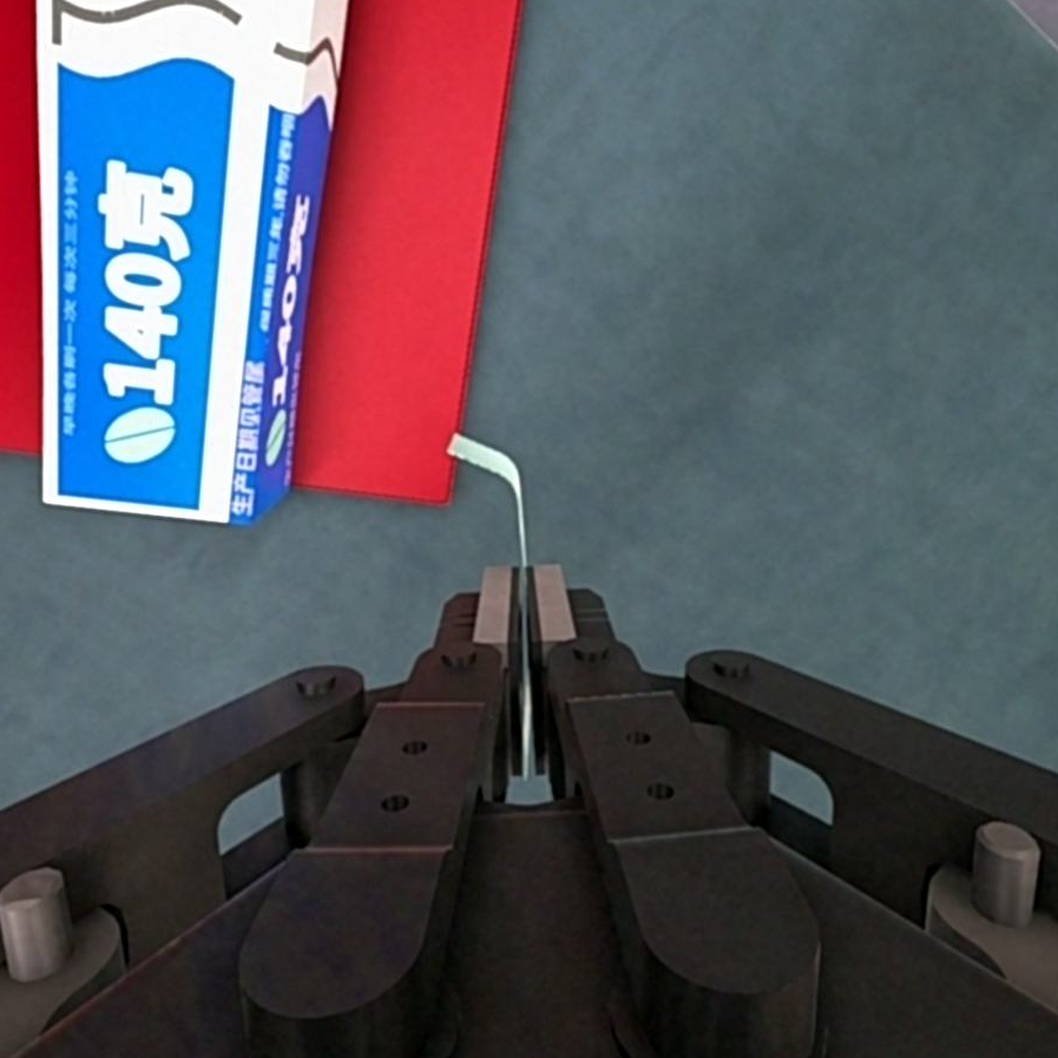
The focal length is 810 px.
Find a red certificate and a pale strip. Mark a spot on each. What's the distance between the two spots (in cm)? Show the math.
Red certificate: pixel (373, 388), depth ≈ 23.6 cm
Pale strip: pixel (499, 460), depth ≈ 15.2 cm
Offset in the image plane ≈ 4.7 cm
Depth offset = 23.6 - 15.2 = 8.4 cm
Distance = sqrt(offset in the image plane^2 + depth offset^2) = sqrt(4.7^2 + 8.4^2) = 9.6 cm
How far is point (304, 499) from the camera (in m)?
0.247
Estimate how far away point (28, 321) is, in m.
0.228
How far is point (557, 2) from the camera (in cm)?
22.1
